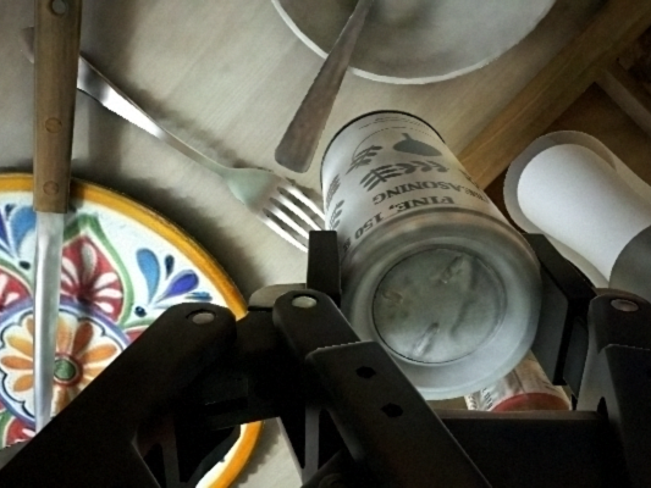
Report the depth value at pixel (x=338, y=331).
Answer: Somewhere near 107 mm.
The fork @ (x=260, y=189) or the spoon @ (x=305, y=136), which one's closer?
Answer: Pretty sure it's the spoon.
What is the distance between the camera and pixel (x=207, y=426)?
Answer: 114 mm from the camera.
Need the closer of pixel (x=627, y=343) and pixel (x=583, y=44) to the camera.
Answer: Looks like pixel (x=627, y=343).
